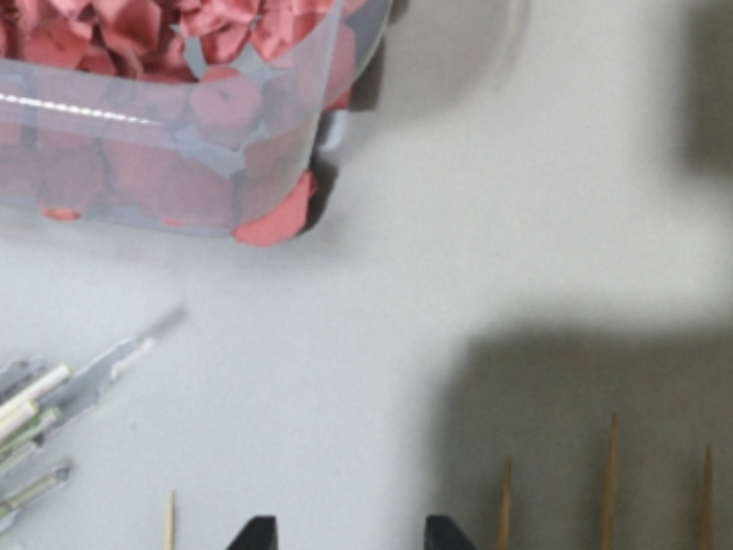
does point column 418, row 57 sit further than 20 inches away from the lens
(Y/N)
N.
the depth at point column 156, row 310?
8.6 inches.
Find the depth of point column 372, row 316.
8.7 inches.
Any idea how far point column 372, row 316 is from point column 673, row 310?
2.9 inches.
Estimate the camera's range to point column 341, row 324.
8.7 inches.
